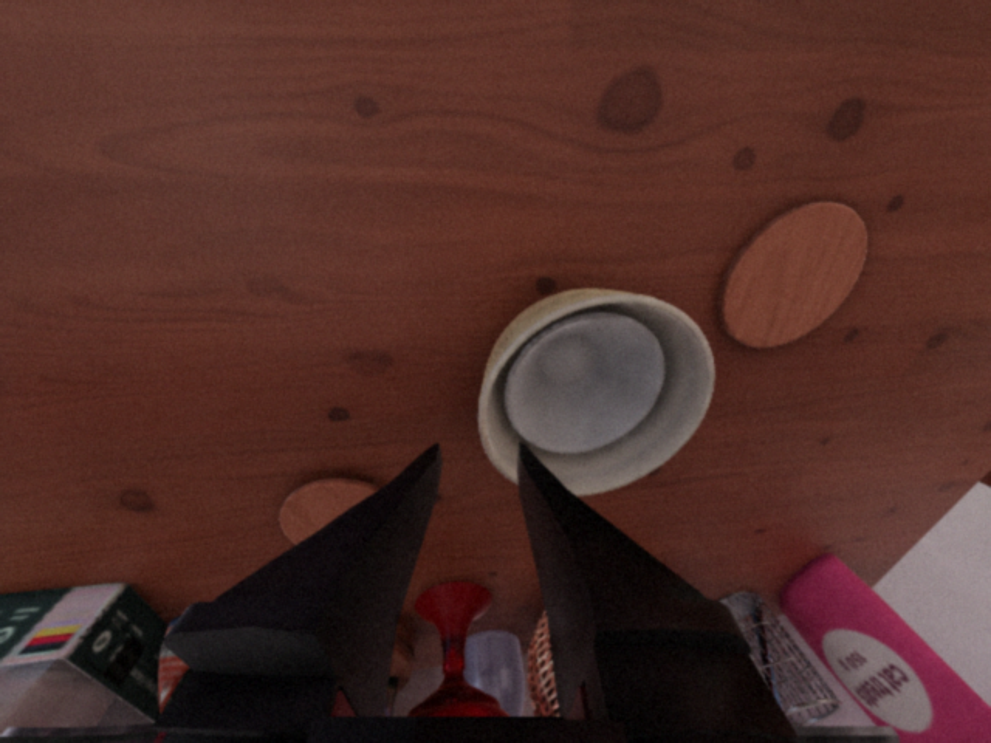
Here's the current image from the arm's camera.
Do you know how wide the white bowl near (610, 378) is? (in millimeters) Number only.
Answer:
87
Is the pink pouch near (906, 692) nearer the camera than the white bowl near (610, 378), or is it the reverse?
Answer:
white bowl
Depth check: which is nearer the camera, the red glass footed bowl near (445, 612) or the wire caddy near (736, 601)?
Answer:
red glass footed bowl
